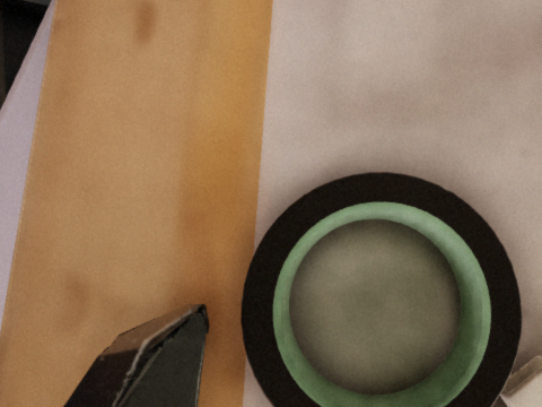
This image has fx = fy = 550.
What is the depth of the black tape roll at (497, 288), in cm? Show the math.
Physical span ≈ 5.3 cm
Edges: (241, 299), (520, 299)
Apparent span = 520 - 241 = 279 px
Depth = focal length · physical span / apparent span = 550 · 5.3 / 279 = 10.4 cm
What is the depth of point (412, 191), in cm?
10.8
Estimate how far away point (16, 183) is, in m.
0.146
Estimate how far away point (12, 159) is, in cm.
14.7
